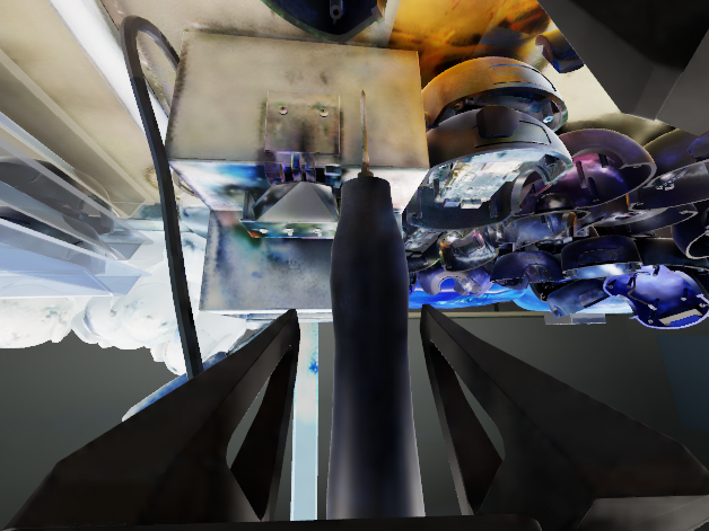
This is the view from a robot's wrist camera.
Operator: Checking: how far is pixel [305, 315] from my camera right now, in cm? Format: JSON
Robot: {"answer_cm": 25.8}
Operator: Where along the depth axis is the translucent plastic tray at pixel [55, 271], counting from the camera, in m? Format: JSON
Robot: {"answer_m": 0.205}
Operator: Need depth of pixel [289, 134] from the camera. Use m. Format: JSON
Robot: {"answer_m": 0.130}
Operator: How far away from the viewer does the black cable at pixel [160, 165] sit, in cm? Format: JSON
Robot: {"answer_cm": 10.4}
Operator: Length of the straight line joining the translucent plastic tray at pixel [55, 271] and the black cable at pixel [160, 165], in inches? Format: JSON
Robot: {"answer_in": 7.3}
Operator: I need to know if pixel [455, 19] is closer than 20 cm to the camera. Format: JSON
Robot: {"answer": true}
